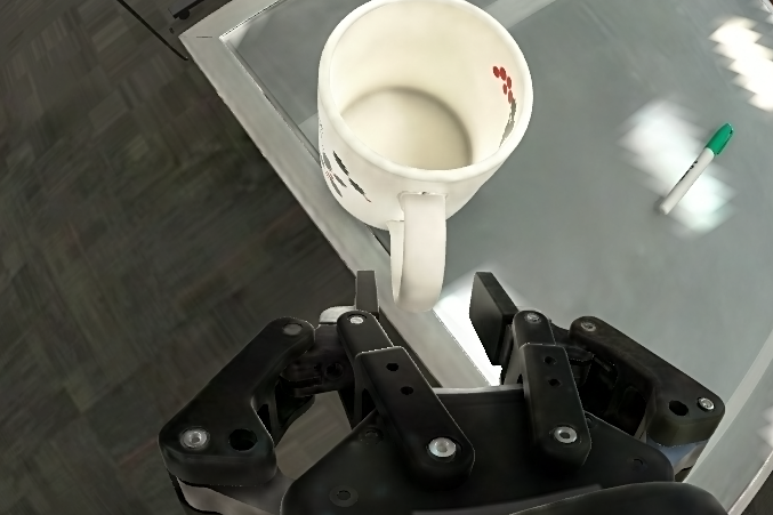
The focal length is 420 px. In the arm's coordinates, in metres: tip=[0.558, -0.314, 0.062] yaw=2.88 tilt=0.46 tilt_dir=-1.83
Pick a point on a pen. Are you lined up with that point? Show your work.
Pen: at (700, 163)
Going straight down, the gripper lands at: (416, 290)
Error right in the image ≈ 0.249 m
Error up in the image ≈ 0.096 m
Image right, in the arm's axes = (cos(yaw), sin(yaw)) = (cos(2.88), sin(2.88)) = (-0.966, 0.259)
Image up, in the arm's axes = (-sin(yaw), cos(yaw)) = (-0.259, -0.966)
Move = error right × image right + error up × image up = 0.249 × (-0.966, 0.259) + 0.096 × (-0.259, -0.966) = (-0.265, -0.028) m
New position = tip + move = (0.558, -0.314) + (-0.265, -0.028) = (0.293, -0.342) m
Distance to move = √((-0.265)² + (-0.028)²) = 0.266 m
Lined up (within 0.02 m)? 0.266 ≥ 0.02, so no
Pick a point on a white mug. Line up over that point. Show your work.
White mug: at (436, 126)
Going straight down, the gripper lands at: (416, 290)
Error right in the image ≈ 0.023 m
Error up in the image ≈ 0.103 m
Image right, in the arm's axes = (cos(yaw), sin(yaw)) = (cos(2.88), sin(2.88)) = (-0.966, 0.259)
Image up, in the arm's axes = (-sin(yaw), cos(yaw)) = (-0.259, -0.966)
Move = error right × image right + error up × image up = 0.023 × (-0.966, 0.259) + 0.103 × (-0.259, -0.966) = (-0.049, -0.094) m
New position = tip + move = (0.558, -0.314) + (-0.049, -0.094) = (0.509, -0.408) m
Distance to move = √((-0.049)² + (-0.094)²) = 0.106 m
Lined up already (within 0.02 m)? 0.106 ≥ 0.02, so no
